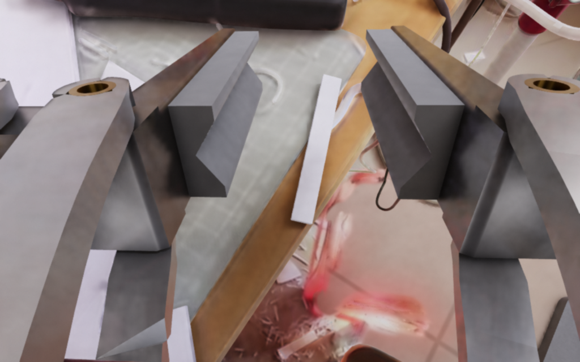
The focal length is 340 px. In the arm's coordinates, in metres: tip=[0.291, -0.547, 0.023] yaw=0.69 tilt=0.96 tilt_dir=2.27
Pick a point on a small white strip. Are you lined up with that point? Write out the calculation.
Small white strip: at (323, 113)
Spot straight below the gripper: (312, 121)
Gap right in the image: about 0.005 m
Gap up in the image: about 0.001 m
Image right, in the arm's axes = (cos(yaw), sin(yaw)) = (cos(0.69), sin(0.69)) = (0.771, 0.637)
Image up, in the arm's axes = (-sin(yaw), cos(yaw)) = (-0.637, 0.771)
Move = gap right * image right + gap up * image up = 0.005 * (0.771, 0.637) + 0.001 * (-0.637, 0.771) = (0.003, 0.004) m
Target = tip + move = (0.291, -0.547) + (0.003, 0.004) = (0.294, -0.543) m
Distance to move = sqrt(0.003^2 + 0.004^2) = 0.005 m
Lined up (within 0.02 m)? 0.005 < 0.02, so yes
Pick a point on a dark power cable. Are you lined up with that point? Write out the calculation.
Dark power cable: at (446, 39)
Spot straight below the gripper: (312, 121)
Gap right in the image: about 0.068 m
Gap up in the image: about 0.054 m
Image right, in the arm's axes = (cos(yaw), sin(yaw)) = (cos(0.69), sin(0.69)) = (0.771, 0.637)
Image up, in the arm's axes = (-sin(yaw), cos(yaw)) = (-0.637, 0.771)
Move = gap right * image right + gap up * image up = 0.068 * (0.771, 0.637) + 0.054 * (-0.637, 0.771) = (0.018, 0.085) m
Target = tip + move = (0.291, -0.547) + (0.018, 0.085) = (0.309, -0.462) m
Distance to move = sqrt(0.018^2 + 0.085^2) = 0.087 m
Lined up (within 0.02 m)? 0.087 >= 0.02, so no
